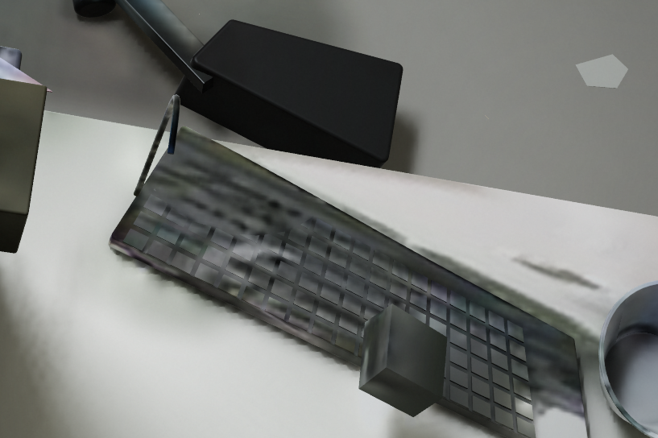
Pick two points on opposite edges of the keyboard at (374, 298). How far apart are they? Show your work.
Physical size ≈ 12.7 cm
Edges: (345, 359), (401, 244)
Apparent size = √((401 − 345)² + (359 − 244)²) = 128 px
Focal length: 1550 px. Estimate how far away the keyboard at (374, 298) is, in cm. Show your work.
Distance = focal length × physical size / apparent size = 1550 × 12.7 / 128 = 153.8 cm
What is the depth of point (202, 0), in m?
2.395
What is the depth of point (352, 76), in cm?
226.6
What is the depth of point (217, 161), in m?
1.464
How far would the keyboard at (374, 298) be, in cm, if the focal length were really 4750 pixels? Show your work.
Distance = focal length × physical size / apparent size = 4750 × 12.7 / 128 = 471.3 cm
